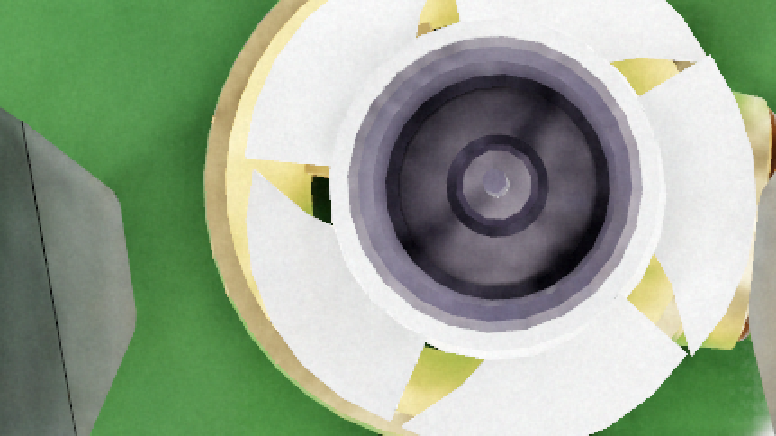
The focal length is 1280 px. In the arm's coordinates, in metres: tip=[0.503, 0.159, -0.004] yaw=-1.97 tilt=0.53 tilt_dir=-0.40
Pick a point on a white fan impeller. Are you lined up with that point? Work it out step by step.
White fan impeller: at (496, 256)
Going straight down, the gripper lands at: (444, 174)
Offset right in the image ~ 0.004 m
Offset up in the image ~ -0.006 m
Image right, in the arm's axes = (cos(yaw), sin(yaw)) = (cos(-1.97), sin(-1.97)) = (-0.389, -0.921)
Image up, in the arm's axes = (-sin(yaw), cos(yaw)) = (0.921, -0.389)
Move = offset right * image right + offset up * image up = 0.004 * (-0.389, -0.921) + (-0.006) * (0.921, -0.389) = (-0.007, -0.001) m
New position = tip + move = (0.503, 0.159) + (-0.007, -0.001) = (0.496, 0.158) m
Distance to move = sqrt((-0.007)**2 + (-0.001)**2) = 0.007 m
Lined up (within 0.02 m)? 0.007 < 0.02, so yes
